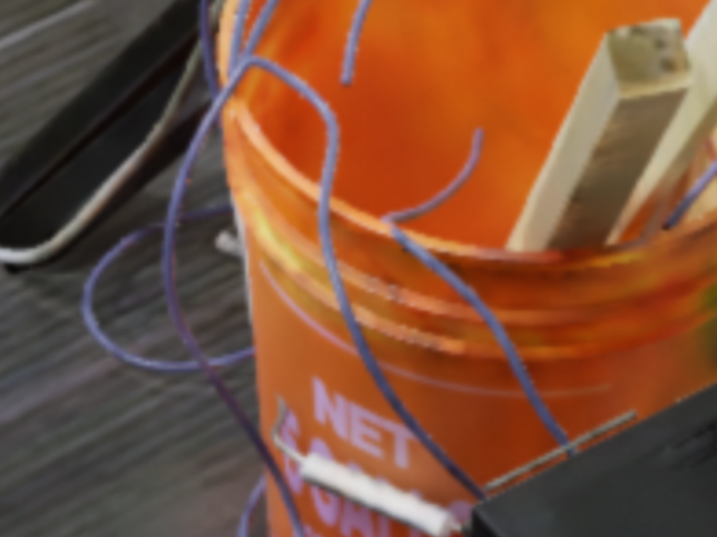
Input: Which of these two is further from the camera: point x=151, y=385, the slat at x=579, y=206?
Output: point x=151, y=385
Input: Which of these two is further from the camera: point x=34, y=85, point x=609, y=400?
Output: point x=34, y=85
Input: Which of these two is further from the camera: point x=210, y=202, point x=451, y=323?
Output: point x=210, y=202
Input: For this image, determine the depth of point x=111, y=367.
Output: about 3.13m
